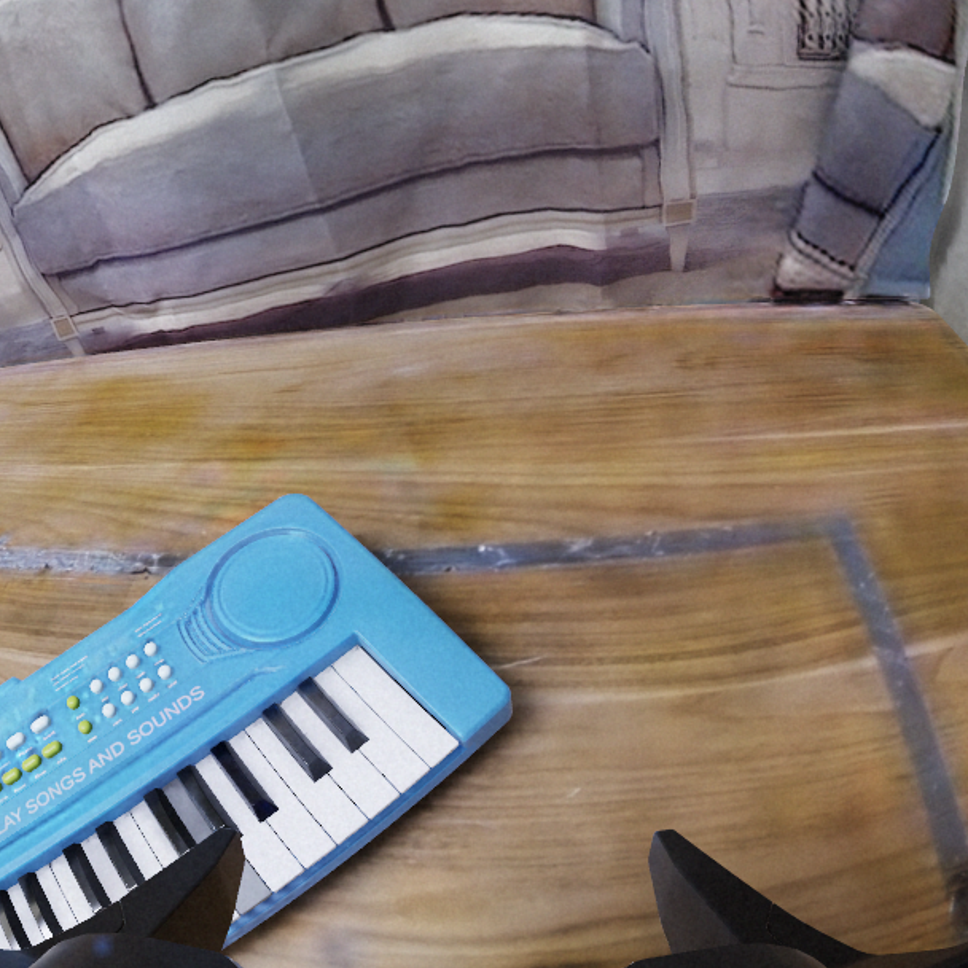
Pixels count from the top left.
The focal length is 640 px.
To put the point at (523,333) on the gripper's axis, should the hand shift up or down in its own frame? up
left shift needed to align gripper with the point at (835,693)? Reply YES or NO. NO
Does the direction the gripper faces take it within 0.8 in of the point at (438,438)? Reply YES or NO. NO
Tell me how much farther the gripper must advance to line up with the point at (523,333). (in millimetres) roughly 426 mm
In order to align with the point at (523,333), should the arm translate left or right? right
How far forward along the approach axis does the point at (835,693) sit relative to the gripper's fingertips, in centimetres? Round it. roughly 14 cm
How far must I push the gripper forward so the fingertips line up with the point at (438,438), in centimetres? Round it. roughly 33 cm
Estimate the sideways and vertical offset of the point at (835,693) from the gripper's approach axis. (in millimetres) 187 mm to the right and 55 mm down
